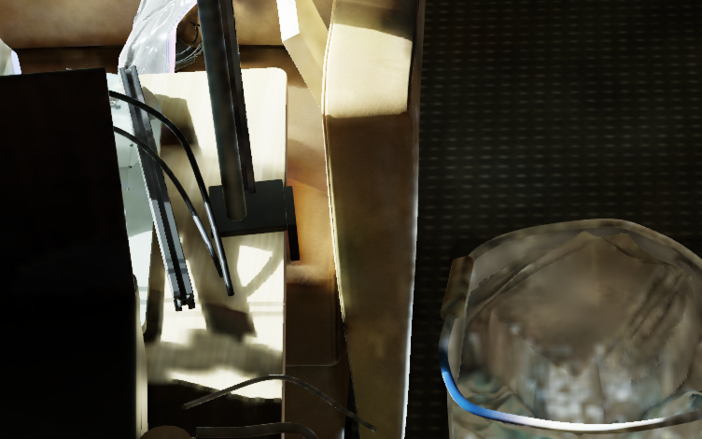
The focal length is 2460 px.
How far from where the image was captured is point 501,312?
120.52 inches

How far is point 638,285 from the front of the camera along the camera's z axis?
3084mm

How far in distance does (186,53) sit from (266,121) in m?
0.62

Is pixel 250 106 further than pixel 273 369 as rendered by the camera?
Yes

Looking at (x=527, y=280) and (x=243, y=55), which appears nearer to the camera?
(x=527, y=280)

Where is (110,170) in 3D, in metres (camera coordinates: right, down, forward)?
(-0.216, -0.044, 2.216)

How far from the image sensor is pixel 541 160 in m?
3.87

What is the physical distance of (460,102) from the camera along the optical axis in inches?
157.94

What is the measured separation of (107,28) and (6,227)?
1.13 m

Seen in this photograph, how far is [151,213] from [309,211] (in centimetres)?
49.5

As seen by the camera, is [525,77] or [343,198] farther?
[525,77]

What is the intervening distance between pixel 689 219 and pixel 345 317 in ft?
3.05

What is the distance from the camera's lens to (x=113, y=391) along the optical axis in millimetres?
2195

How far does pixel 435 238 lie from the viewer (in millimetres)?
3727

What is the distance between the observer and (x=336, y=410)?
122.15 inches

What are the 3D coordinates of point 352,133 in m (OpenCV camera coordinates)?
(0.002, -0.098, 2.804)

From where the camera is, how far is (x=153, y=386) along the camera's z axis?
2.37m

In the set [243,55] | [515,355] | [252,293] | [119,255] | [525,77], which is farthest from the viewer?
[525,77]

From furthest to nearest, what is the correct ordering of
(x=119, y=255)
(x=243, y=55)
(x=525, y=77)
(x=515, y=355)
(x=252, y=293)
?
(x=525, y=77)
(x=243, y=55)
(x=515, y=355)
(x=252, y=293)
(x=119, y=255)

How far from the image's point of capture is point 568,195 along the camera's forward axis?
12.436 ft

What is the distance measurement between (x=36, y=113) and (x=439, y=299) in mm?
1500

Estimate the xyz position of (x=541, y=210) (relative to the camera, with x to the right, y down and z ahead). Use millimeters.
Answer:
(292, -14, 3765)

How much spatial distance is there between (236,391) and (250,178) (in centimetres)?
30.5
